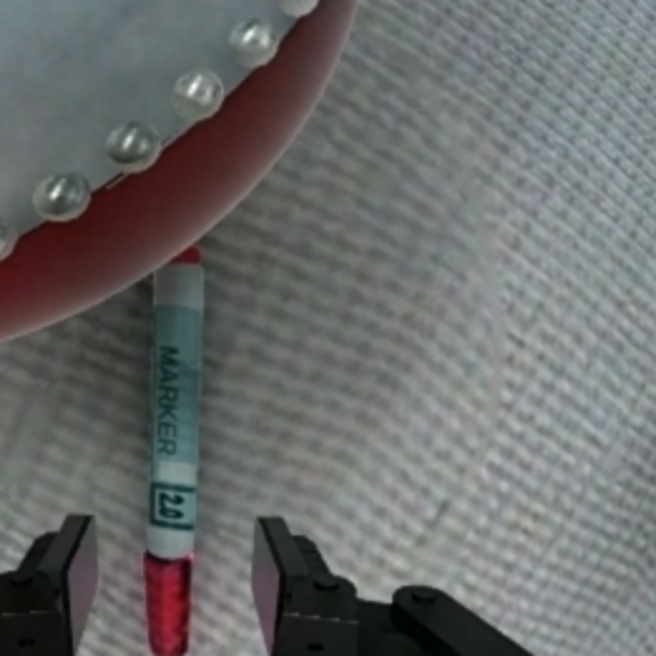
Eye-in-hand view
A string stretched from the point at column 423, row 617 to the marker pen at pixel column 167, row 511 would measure 116 mm.
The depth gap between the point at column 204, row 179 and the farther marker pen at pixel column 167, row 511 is 82 mm.
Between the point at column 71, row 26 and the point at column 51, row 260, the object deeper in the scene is the point at column 51, row 260.
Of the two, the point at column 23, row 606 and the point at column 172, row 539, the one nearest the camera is the point at column 23, row 606.
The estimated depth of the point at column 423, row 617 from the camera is 98 mm.
